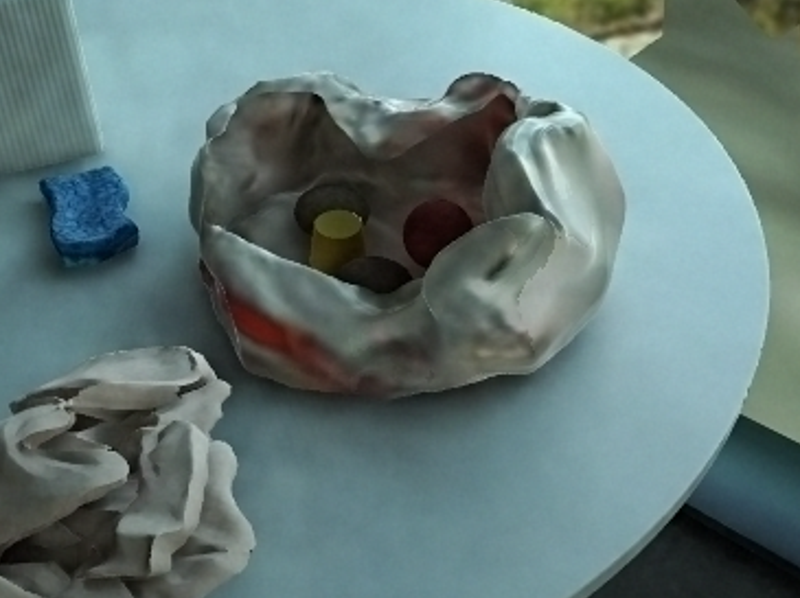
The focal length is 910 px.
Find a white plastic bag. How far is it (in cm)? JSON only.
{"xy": [522, 244], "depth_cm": 53.9}
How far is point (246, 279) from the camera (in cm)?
63.0
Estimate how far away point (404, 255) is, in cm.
74.5
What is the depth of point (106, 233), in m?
0.725
